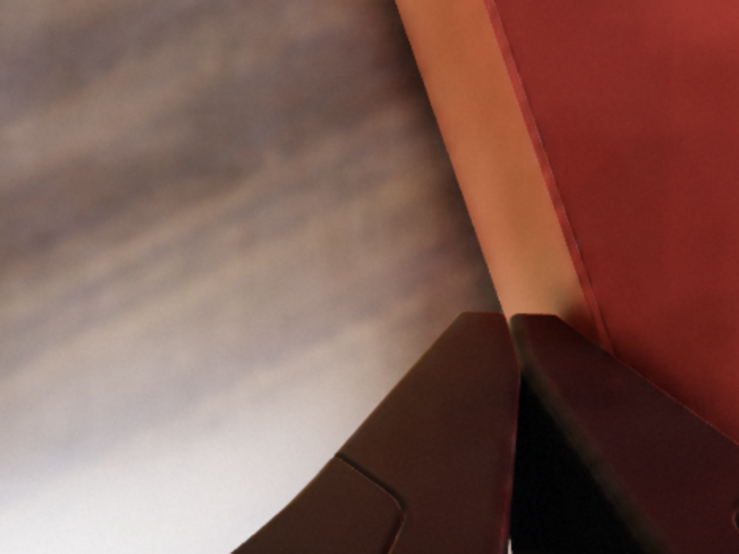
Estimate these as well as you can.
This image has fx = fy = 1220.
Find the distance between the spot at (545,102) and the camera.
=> approx. 93 millimeters
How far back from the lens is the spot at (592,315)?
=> approx. 95 millimeters
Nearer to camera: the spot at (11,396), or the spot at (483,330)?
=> the spot at (483,330)
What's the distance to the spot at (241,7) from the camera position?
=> approx. 124 millimeters
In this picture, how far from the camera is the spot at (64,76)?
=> approx. 123 millimeters
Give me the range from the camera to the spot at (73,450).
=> approx. 126 millimeters
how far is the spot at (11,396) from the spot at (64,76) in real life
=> approx. 33 millimeters
